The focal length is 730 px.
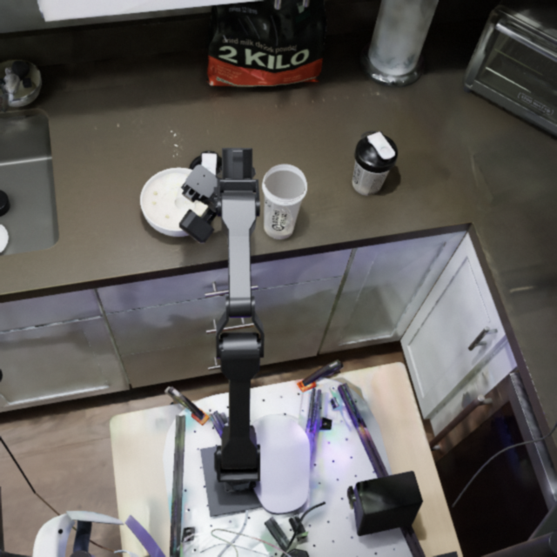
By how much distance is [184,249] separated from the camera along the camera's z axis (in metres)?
1.632

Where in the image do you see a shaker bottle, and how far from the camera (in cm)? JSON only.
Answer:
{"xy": [368, 184], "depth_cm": 167.7}

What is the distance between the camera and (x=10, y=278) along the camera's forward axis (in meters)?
1.571

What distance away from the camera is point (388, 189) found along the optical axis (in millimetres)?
1741

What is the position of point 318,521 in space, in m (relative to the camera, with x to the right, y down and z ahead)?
(0.084, 0.505, 1.510)

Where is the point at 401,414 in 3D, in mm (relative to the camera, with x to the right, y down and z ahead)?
(277, 306, 1635)

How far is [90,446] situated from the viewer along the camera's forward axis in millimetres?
2345

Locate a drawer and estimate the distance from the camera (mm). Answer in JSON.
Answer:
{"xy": [178, 359], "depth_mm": 2164}

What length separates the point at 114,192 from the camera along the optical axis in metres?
1.684

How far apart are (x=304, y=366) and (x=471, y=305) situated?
2.700 feet

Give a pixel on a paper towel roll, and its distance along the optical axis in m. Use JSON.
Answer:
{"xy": [397, 49], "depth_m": 1.783}

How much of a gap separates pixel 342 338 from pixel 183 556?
1.015 m

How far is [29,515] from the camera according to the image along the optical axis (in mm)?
2239

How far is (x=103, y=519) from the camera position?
1278mm

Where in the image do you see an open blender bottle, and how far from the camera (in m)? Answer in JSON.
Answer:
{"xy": [288, 186], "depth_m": 1.595}

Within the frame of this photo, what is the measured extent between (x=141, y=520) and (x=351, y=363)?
1.181 meters

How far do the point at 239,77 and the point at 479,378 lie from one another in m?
0.976

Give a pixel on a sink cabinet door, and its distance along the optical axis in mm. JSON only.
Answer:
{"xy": [69, 368], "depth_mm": 2054}

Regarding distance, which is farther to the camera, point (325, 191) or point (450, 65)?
point (450, 65)

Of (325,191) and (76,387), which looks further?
(76,387)

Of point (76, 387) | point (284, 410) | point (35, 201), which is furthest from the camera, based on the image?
point (76, 387)

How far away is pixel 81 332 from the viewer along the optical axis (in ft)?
6.061
